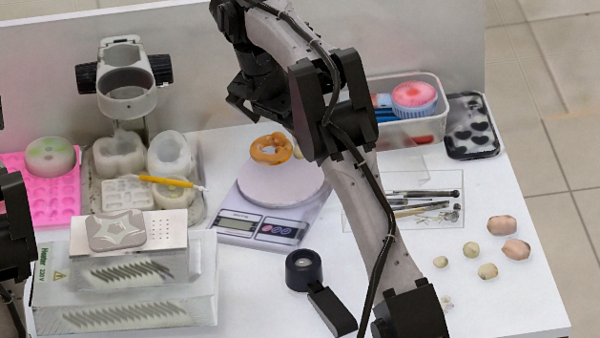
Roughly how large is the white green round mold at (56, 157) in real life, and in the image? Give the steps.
Actual span ≈ 7.7 cm
Opposite edges: (24, 157), (77, 157)
Span in pixels = 77 - 24 = 53 px
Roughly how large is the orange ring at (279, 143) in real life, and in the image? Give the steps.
Actual span ≈ 6.2 cm
Opposite edges: (251, 156), (291, 143)
Span in pixels = sqrt((291 - 251)^2 + (156 - 143)^2) = 42 px
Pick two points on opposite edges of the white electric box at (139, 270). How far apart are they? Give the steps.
Actual span ≈ 24.8 cm
Opposite edges: (32, 277), (218, 266)
Span in pixels = sqrt((218 - 32)^2 + (277 - 266)^2) = 186 px
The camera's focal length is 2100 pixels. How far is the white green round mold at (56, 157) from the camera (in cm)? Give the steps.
Depth = focal length * actual span / span in pixels = 2100 * 7.7 / 53 = 305.1 cm
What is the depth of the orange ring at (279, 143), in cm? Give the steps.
Depth = focal length * actual span / span in pixels = 2100 * 6.2 / 42 = 310.0 cm
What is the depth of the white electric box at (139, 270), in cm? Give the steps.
Depth = focal length * actual span / span in pixels = 2100 * 24.8 / 186 = 280.0 cm
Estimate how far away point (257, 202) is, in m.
3.00
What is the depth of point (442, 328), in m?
2.61
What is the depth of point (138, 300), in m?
2.76
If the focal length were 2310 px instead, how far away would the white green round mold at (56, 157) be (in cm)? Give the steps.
Depth = focal length * actual span / span in pixels = 2310 * 7.7 / 53 = 335.6 cm
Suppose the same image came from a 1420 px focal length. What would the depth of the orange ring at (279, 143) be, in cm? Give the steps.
Depth = focal length * actual span / span in pixels = 1420 * 6.2 / 42 = 209.6 cm
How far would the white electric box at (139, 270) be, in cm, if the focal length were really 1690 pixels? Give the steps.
Depth = focal length * actual span / span in pixels = 1690 * 24.8 / 186 = 225.3 cm
